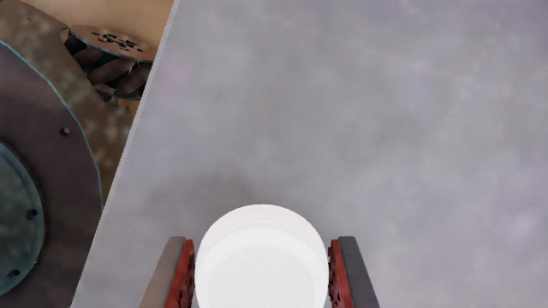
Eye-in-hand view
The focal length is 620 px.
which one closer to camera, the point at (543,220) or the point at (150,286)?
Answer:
point at (150,286)
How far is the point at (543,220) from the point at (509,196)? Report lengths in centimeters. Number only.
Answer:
1.8
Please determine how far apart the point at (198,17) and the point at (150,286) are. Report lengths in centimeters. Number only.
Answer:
10.1
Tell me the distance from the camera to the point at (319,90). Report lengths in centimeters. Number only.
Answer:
22.8
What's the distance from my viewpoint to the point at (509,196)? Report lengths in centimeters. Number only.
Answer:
24.1
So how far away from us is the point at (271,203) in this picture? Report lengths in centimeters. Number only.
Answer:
24.1
